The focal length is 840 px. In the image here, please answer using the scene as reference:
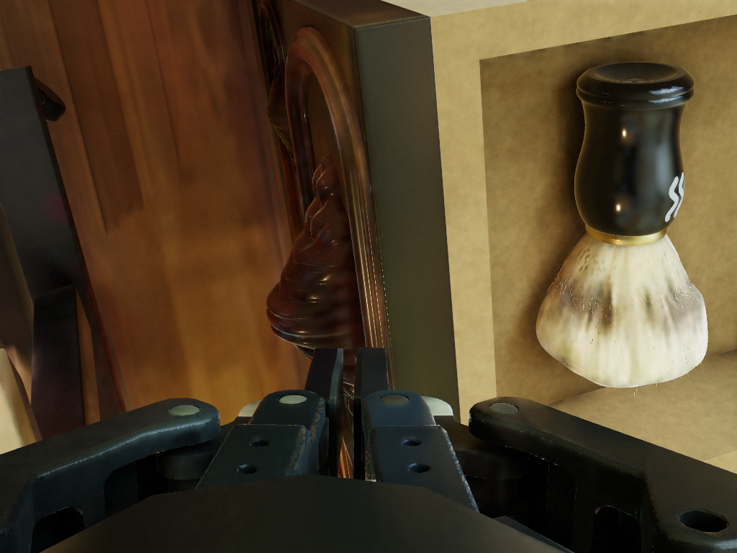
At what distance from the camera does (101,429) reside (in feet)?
0.444

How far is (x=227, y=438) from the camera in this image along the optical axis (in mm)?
121

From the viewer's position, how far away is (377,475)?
11.0 centimetres

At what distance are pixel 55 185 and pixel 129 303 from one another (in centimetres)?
27.0

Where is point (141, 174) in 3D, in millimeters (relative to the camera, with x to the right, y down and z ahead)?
(-307, -138, 1133)

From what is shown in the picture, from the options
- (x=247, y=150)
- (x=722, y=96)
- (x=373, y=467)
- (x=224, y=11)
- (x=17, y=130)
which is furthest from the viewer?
(x=247, y=150)

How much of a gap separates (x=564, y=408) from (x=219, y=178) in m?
0.907

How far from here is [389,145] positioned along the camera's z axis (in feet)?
0.685

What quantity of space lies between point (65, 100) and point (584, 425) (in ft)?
3.441

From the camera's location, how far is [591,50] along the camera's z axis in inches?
10.88

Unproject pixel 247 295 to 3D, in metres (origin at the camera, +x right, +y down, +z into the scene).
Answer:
(-0.181, 0.029, 1.254)

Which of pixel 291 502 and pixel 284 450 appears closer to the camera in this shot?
pixel 291 502

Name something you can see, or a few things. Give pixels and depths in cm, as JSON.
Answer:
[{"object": "shaving brush", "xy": [592, 329], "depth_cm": 28.4}]

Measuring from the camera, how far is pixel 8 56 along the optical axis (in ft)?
3.362

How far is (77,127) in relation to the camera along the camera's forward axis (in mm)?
1083

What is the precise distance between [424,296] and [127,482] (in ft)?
0.360

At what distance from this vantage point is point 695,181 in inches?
12.27

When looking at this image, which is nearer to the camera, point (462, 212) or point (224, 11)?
point (462, 212)
